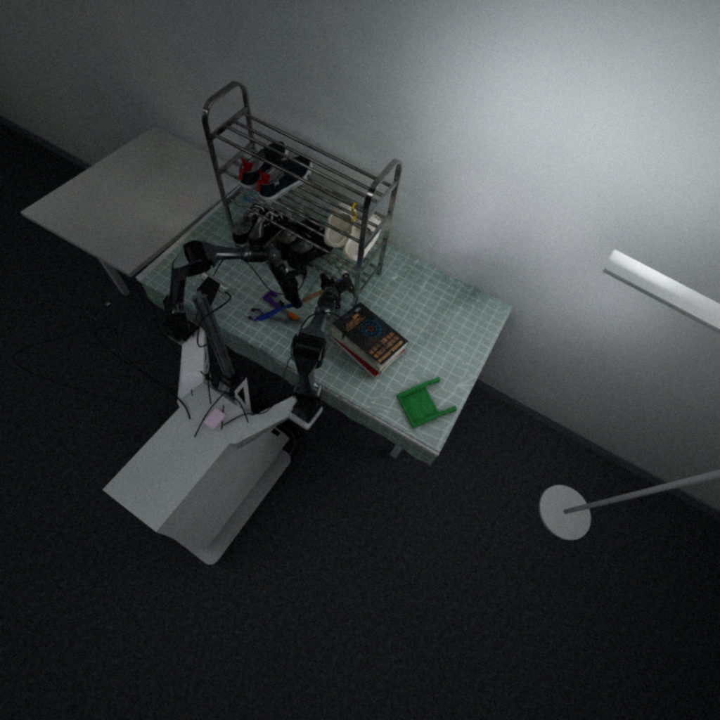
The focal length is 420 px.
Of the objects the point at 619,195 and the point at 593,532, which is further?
the point at 593,532

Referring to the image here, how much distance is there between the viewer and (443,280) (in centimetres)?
193.2

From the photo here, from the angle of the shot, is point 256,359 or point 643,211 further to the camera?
point 256,359

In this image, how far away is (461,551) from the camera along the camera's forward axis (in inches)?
83.38

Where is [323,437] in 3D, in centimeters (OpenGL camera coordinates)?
(-19.9, -42.7, -231.2)

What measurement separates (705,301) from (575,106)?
2.100 ft

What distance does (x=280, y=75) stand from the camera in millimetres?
1605

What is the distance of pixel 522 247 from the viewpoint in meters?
1.636

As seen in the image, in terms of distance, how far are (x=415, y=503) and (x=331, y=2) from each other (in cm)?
209.9

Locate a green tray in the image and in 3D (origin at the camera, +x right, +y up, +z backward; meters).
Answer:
(413,403), at (0.206, -0.170, -1.630)

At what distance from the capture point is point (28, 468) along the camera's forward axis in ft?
6.870

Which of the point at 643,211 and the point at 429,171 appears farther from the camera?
the point at 429,171

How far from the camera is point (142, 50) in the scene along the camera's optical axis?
6.148 ft

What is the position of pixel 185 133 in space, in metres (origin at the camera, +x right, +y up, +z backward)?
(-0.895, 1.161, -2.156)

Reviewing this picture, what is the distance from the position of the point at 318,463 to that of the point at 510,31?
1.922 metres

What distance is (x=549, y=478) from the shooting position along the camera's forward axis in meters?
2.334

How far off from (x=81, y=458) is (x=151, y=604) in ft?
2.644

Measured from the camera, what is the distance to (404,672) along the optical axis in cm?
186.8

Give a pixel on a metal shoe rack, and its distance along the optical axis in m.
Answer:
(230, 86), 1.436 m
